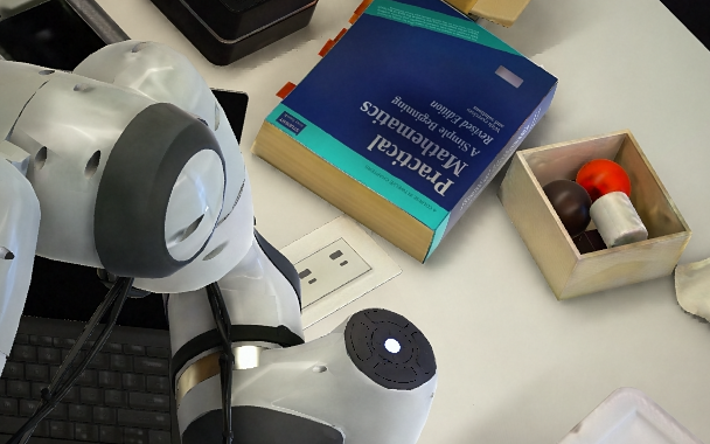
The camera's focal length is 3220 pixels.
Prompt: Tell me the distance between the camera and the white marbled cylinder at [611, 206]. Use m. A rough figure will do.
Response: 2.8 m

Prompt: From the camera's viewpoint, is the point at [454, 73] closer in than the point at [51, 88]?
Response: No

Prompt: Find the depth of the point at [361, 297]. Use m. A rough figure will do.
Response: 2.8 m

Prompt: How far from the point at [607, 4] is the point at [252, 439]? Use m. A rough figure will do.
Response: 1.0 m

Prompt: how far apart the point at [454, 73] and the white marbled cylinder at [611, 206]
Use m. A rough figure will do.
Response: 0.2 m

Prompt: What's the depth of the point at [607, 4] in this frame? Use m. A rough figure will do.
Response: 3.1 m

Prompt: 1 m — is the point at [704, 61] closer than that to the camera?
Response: No

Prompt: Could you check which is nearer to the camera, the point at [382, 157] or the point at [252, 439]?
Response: The point at [252, 439]

